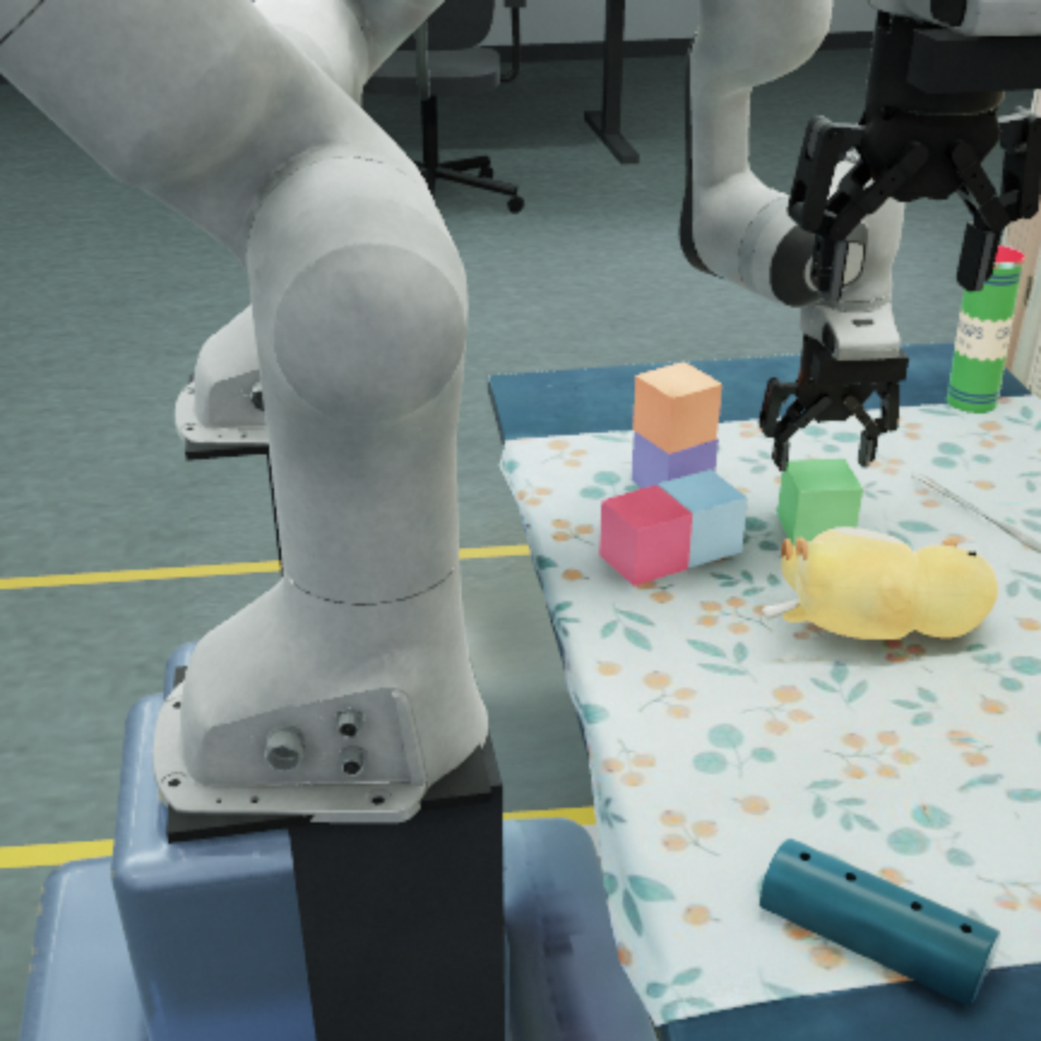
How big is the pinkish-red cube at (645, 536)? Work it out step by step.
True size ≈ 10.2 cm
Opposite edges: (645, 488), (645, 581)
Apparent size = 581 - 488 = 93 px
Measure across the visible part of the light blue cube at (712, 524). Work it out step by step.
True size ≈ 9.7 cm
Opposite edges: (697, 473), (722, 557)
Apparent size = sqrt((722 - 697)^2 + (557 - 473)^2) = 88 px
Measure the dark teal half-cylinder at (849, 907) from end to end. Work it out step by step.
True size ≈ 17.2 cm
Opposite edges: (767, 871), (990, 970)
Apparent size = sqrt((990 - 767)^2 + (970 - 871)^2) = 244 px
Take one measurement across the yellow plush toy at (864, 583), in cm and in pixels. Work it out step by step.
True size ≈ 20.6 cm
Opposite edges: (783, 576), (997, 596)
Apparent size = sqrt((997 - 783)^2 + (596 - 576)^2) = 215 px
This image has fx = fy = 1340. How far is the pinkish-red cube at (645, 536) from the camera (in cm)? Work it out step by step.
Depth = focal length * true size / apparent size = 1340 * 10.2 / 93 = 147.0 cm
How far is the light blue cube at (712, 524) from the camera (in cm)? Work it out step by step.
Depth = focal length * true size / apparent size = 1340 * 9.7 / 88 = 147.7 cm
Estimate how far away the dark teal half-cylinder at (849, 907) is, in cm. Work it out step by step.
Depth = focal length * true size / apparent size = 1340 * 17.2 / 244 = 94.5 cm
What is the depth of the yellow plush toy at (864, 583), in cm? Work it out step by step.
Depth = focal length * true size / apparent size = 1340 * 20.6 / 215 = 128.4 cm
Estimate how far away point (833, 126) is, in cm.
73.5
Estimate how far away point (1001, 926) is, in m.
1.03
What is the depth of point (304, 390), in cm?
64.7
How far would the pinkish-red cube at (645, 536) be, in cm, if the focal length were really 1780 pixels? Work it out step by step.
Depth = focal length * true size / apparent size = 1780 * 10.2 / 93 = 195.2 cm
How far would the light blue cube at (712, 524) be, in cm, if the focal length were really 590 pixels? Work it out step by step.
Depth = focal length * true size / apparent size = 590 * 9.7 / 88 = 65.0 cm
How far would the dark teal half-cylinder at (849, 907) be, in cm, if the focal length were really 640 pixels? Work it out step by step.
Depth = focal length * true size / apparent size = 640 * 17.2 / 244 = 45.1 cm
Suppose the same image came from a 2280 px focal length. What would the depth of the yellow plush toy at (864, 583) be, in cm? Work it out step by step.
Depth = focal length * true size / apparent size = 2280 * 20.6 / 215 = 218.5 cm
